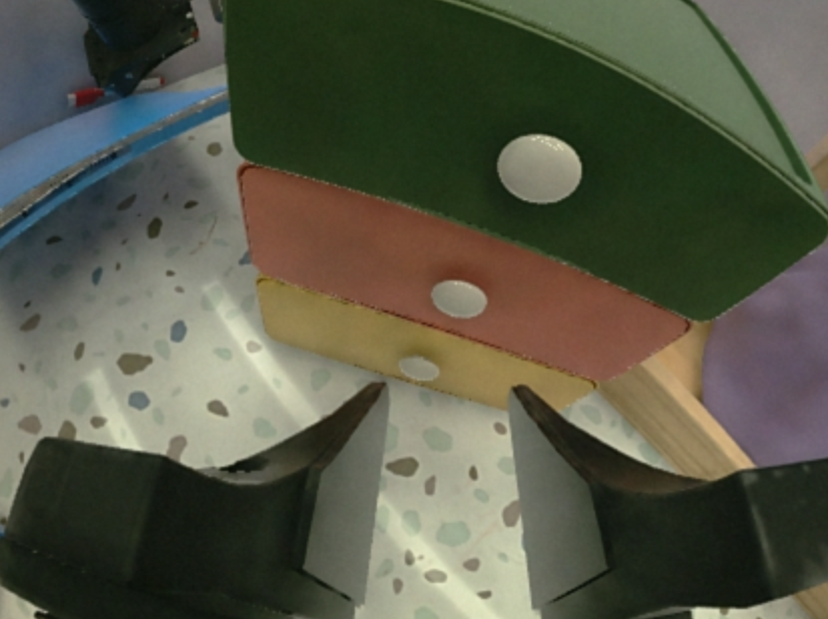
**Question:** would 29 millimetres of forward travel leave the gripper short of the blue folder at pixel <45, 171>
A) Yes
B) No
**Answer:** A

**Question:** Would the hand remain short of the point at <542, 63> following a 40 millimetres forward move along its axis?
A) No
B) Yes
**Answer:** A

**Question:** Is the target, the blue folder at pixel <45, 171>, left or right of where the fingers are?
A) left
B) right
**Answer:** A

